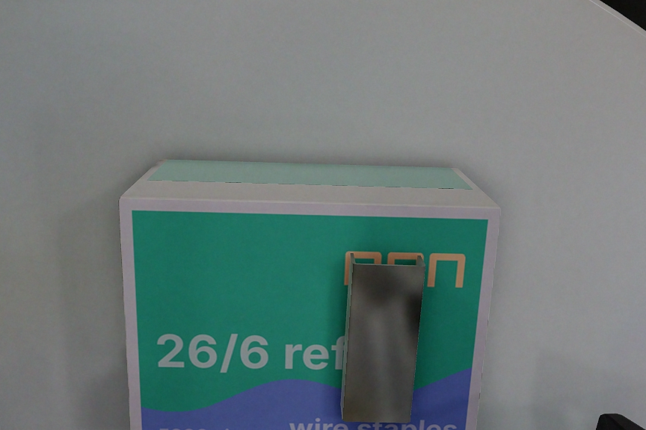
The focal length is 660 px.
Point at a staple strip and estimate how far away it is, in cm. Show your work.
Position in the image: (383, 293)
Edge pixels: (344, 336), (417, 340)
Span in the image = sqrt((417 - 344)^2 + (340 - 336)^2) = 73 px
Real span ≈ 1.3 cm
Depth = focal length * real span / span in the image = 660 * 1.3 / 73 = 11.8 cm
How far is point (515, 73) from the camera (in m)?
0.141
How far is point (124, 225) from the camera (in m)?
0.112
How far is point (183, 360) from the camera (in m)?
0.119
